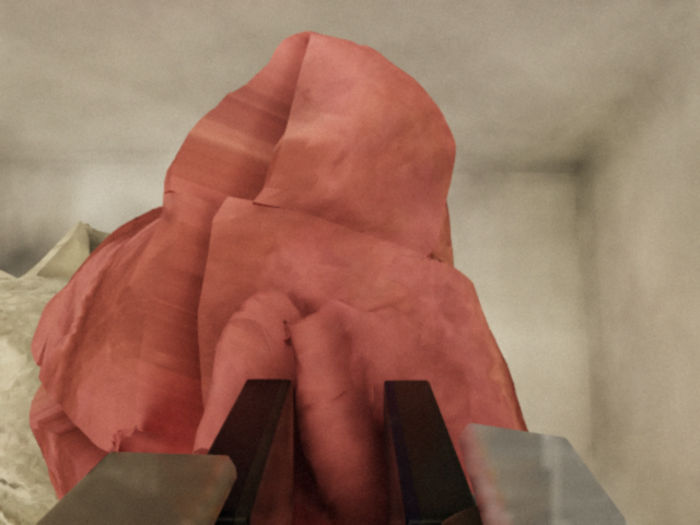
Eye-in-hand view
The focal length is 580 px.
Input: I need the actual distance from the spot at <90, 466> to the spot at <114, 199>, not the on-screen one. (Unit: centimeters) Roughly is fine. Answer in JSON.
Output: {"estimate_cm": 23}
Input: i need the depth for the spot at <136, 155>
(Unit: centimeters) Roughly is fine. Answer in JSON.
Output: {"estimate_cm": 32}
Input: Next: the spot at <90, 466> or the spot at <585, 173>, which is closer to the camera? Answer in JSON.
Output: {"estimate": "spot at <90, 466>"}
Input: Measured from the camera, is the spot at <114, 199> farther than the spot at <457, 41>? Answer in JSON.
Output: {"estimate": true}
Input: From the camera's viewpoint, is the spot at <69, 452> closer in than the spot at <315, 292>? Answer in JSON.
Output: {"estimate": false}
